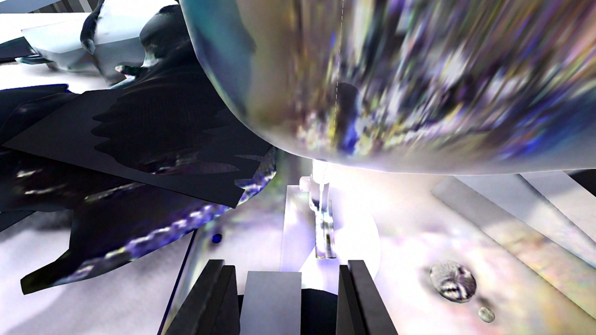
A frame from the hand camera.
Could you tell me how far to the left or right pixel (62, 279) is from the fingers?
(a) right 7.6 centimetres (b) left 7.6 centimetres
b

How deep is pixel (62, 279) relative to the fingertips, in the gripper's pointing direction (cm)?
1.5 centimetres.

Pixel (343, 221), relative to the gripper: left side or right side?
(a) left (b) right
b

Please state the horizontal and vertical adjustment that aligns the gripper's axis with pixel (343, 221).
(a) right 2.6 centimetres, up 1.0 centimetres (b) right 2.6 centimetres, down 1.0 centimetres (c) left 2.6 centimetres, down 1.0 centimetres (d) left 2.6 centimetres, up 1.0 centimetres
b

